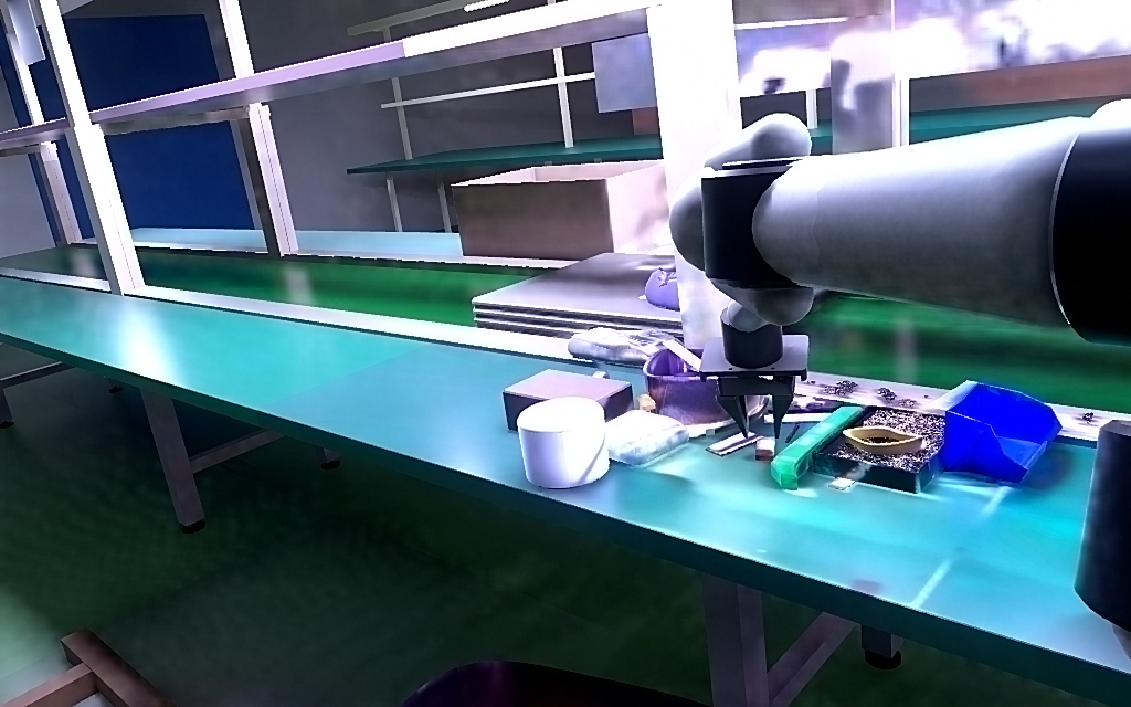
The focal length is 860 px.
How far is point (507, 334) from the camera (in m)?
1.464
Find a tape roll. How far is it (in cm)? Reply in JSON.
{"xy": [916, 444], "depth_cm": 80.7}
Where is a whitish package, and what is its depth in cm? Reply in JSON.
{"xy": [625, 435], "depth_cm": 92.0}
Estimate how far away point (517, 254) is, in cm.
216.6
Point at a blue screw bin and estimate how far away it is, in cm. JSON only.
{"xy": [995, 447], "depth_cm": 77.0}
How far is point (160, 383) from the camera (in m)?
1.505
